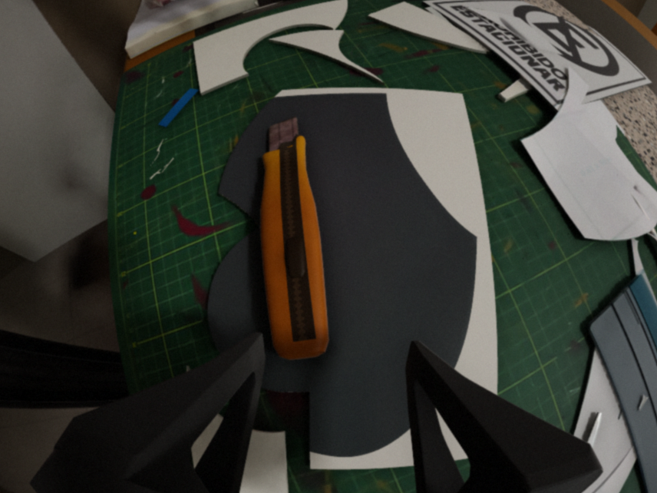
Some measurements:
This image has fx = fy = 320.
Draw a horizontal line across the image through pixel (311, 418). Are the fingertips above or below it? above
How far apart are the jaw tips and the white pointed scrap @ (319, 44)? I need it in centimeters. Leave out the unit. 25.4
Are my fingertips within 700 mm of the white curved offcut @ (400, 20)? yes
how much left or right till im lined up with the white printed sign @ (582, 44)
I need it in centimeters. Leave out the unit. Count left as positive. -28.7
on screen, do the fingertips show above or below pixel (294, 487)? above
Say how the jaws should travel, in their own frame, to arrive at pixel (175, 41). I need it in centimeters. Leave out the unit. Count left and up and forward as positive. 19.7, 18.8, 26.1
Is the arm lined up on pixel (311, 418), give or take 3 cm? no
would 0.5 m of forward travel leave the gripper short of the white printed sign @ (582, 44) no
